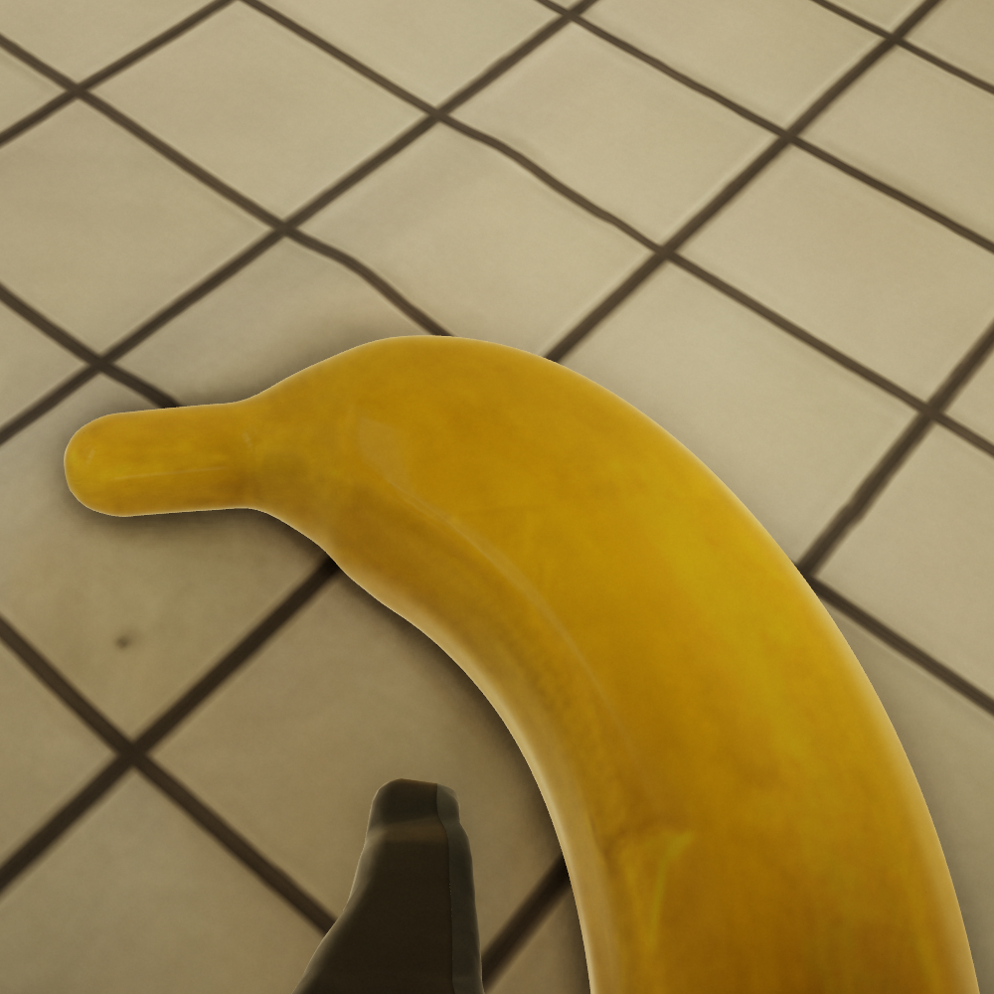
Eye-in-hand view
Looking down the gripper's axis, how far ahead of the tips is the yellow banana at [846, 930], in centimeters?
0.9 cm.
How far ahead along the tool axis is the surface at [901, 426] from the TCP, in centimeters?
10.5 cm.
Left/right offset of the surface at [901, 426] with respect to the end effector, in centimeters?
4.3 cm right.
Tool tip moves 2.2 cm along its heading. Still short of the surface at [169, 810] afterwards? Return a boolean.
True
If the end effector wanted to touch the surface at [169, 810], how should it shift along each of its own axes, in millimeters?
61 mm left, 21 mm down, 54 mm forward.
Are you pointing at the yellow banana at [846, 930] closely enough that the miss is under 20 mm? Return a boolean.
True
